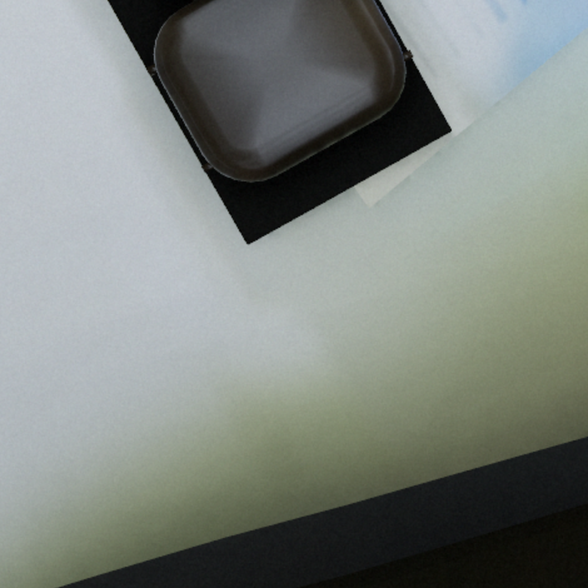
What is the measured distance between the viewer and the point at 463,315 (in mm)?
238

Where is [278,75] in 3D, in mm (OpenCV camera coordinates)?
(-3, -46, 219)

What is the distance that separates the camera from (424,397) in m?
0.239

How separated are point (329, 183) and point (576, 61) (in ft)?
0.208

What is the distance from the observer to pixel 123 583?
0.595 ft

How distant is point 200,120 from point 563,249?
8.6 centimetres

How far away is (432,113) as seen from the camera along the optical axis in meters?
0.231

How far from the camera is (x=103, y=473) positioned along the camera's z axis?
244mm

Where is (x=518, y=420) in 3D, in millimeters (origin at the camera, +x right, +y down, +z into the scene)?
(51, 29, 239)

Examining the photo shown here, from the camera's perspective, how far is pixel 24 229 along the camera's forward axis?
0.241 m

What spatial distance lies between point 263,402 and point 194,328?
2.3 cm

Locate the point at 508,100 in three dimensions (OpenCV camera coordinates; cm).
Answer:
(4.9, -4.4, 23.3)

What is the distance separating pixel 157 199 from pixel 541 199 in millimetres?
87

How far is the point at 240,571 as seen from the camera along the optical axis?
0.168m

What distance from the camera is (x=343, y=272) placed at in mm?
238

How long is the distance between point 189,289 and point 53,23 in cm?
6.7

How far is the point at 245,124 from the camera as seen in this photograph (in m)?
0.221
